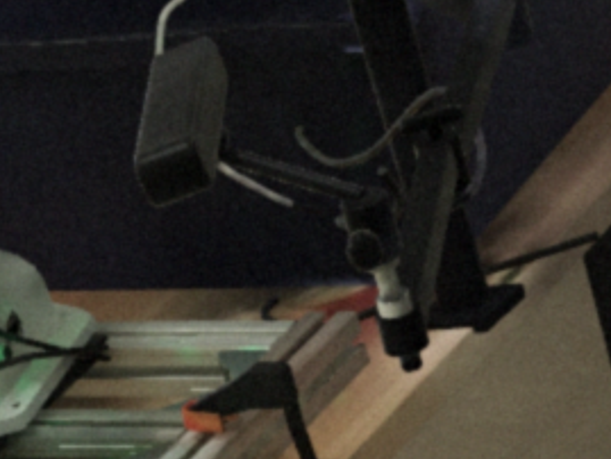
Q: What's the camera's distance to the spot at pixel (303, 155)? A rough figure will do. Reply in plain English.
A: About 10 feet.
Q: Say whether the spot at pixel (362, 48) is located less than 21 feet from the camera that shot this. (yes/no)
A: Yes.
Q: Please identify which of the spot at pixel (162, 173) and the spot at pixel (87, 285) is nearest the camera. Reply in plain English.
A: The spot at pixel (162, 173).
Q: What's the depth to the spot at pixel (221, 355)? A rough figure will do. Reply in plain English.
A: I'd estimate 10 feet.
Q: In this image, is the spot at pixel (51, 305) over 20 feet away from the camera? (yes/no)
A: No.
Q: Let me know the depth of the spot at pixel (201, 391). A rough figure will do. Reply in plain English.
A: Estimated at 10 feet.
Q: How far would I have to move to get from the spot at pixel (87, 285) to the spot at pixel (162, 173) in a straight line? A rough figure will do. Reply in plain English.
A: Roughly 3 feet.
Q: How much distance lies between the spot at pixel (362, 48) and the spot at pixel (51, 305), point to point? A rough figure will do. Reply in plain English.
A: About 1 foot, straight-line.
